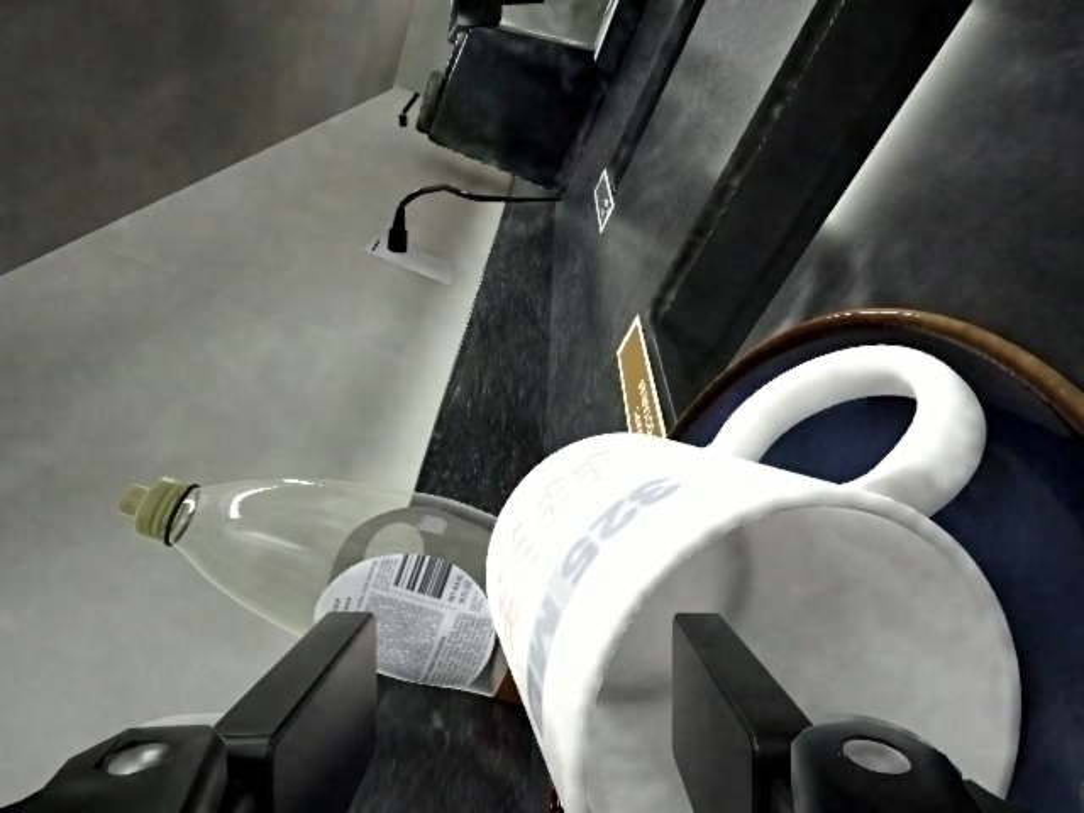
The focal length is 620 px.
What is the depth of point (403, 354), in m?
0.62
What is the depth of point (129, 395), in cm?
44.2
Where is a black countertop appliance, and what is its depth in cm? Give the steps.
Position in the image: (495, 73)
Opposite edges: (447, 33), (604, 98)
Size in pixels = √((604 − 447)² + (98 − 33)²) = 170 px
Real size ≈ 28.4 cm
Depth = focal length × real size ÷ size in pixels = 620 × 28.4 ÷ 170 = 103.6 cm
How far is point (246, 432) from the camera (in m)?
0.46
